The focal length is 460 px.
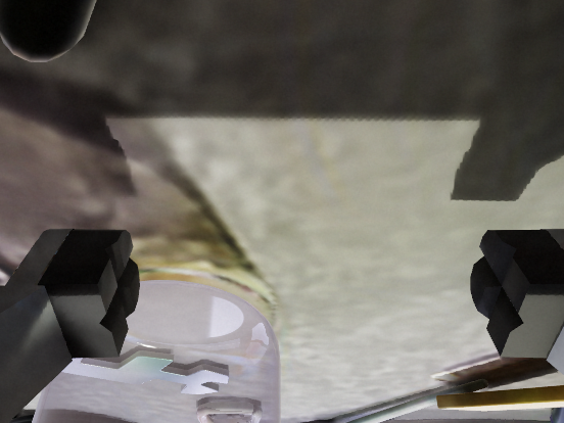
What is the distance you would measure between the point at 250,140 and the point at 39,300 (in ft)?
0.148

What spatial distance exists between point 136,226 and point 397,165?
0.203 feet

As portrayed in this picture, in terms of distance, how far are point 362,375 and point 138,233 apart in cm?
12.2

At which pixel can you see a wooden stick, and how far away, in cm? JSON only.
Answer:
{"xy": [445, 403], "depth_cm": 18.7}

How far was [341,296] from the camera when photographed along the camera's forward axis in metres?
0.137

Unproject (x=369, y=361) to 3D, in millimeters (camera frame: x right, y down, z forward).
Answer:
(34, 58, 179)

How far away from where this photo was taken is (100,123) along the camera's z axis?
8.4cm

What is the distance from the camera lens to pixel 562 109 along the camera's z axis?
82mm

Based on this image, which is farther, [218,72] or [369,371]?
[369,371]

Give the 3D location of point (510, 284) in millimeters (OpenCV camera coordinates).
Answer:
(39, 12, 79)

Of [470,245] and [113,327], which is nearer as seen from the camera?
[113,327]

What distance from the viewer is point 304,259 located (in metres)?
0.121

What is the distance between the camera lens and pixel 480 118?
0.273ft

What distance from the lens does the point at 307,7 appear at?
6.7cm

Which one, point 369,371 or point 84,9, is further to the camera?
point 369,371

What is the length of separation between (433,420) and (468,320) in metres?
0.126

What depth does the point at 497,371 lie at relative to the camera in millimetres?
187

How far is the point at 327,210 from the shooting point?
0.105 meters
